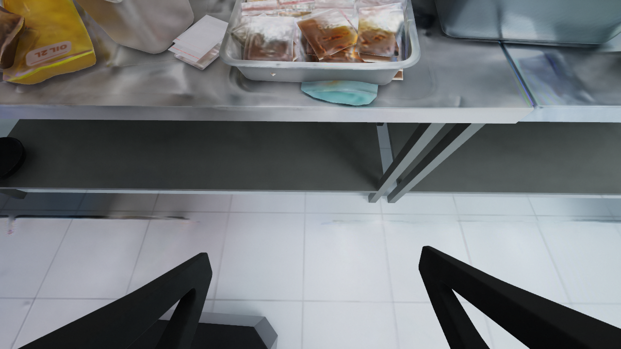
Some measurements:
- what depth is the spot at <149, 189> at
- approximately 40.5 in
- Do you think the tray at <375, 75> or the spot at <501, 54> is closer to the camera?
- the tray at <375, 75>
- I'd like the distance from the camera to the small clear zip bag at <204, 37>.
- approximately 16.9 in
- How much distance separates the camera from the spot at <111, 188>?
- approximately 40.5 in
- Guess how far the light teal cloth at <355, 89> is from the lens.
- approximately 14.6 in
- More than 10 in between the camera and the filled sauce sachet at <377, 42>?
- yes
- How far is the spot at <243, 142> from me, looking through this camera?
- approximately 44.5 in
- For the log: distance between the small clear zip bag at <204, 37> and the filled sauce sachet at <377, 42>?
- approximately 13.0 in
